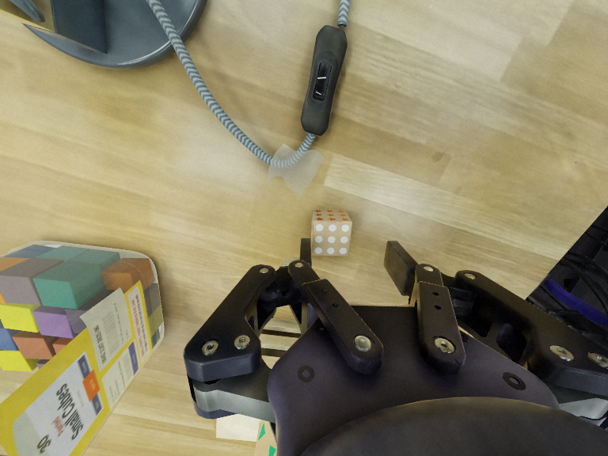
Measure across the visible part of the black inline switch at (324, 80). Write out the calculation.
True size: about 1.9 cm
Opposite edges: (309, 78), (337, 83)
Size in pixels = sqrt((337 - 309)^2 + (83 - 78)^2) = 28 px
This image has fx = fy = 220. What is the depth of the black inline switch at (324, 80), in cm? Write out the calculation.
Depth = focal length * true size / size in pixels = 220 * 1.9 / 28 = 14.9 cm
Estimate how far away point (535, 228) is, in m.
0.199
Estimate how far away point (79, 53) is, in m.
0.143
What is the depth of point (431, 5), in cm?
14.1
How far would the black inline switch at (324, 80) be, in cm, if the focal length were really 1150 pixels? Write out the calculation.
Depth = focal length * true size / size in pixels = 1150 * 1.9 / 28 = 78.0 cm
